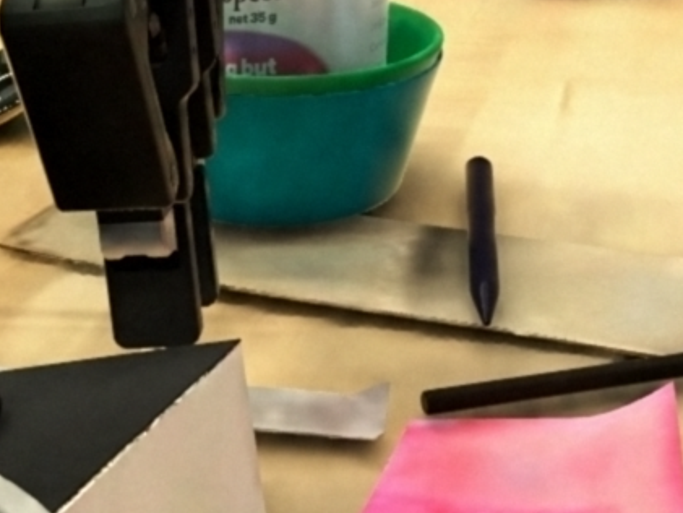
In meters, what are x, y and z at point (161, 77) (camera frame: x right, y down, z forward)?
(-0.041, -0.041, 0.349)

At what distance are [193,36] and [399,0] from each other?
43.0cm

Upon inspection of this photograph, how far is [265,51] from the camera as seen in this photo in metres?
0.498

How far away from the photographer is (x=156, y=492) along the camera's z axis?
30.1cm

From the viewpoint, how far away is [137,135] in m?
0.322

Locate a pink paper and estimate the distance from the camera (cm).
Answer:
(429, 484), 38.5 cm

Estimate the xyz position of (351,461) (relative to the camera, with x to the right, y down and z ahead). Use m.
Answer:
(0.002, 0.052, 0.395)

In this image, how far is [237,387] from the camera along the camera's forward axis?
1.084 ft

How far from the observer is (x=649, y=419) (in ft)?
1.313

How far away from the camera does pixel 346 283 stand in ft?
1.573

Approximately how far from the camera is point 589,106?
63.5cm

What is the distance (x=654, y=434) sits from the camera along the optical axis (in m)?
0.392

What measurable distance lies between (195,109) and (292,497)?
0.328ft

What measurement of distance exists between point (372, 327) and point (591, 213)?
0.377 feet
